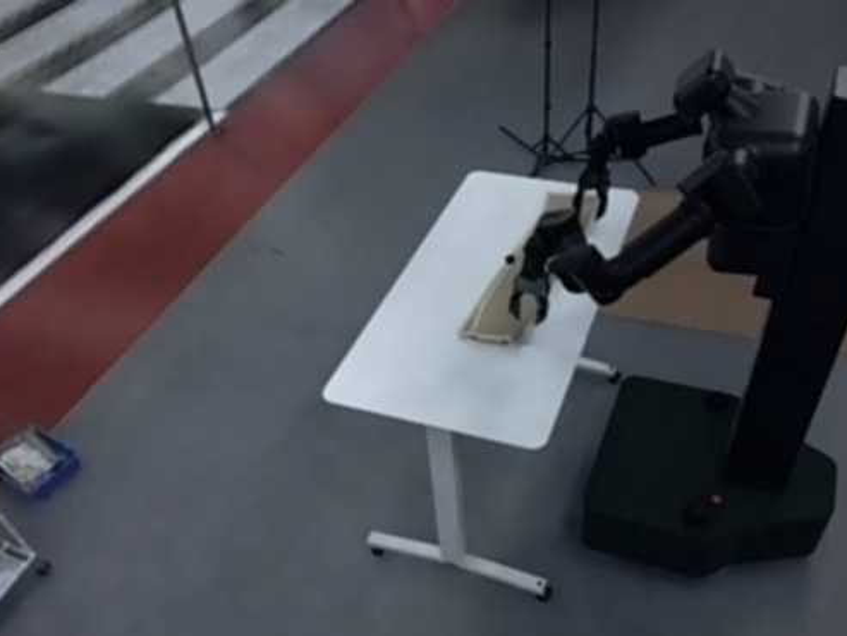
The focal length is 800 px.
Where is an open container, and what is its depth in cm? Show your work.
Pixel: (31, 485)
Edge pixels: (8, 474), (42, 436)
Apparent size = √((42 - 8)² + (474 - 436)²) = 51 px
Actual size ≈ 18.2 cm
Distance from the camera = focal length · actual size / apparent size = 800 · 18.2 / 51 = 285.5 cm
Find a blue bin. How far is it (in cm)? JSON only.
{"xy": [64, 473], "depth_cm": 296.4}
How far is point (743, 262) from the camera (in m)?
1.83
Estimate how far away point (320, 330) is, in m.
3.50
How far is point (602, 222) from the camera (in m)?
2.53
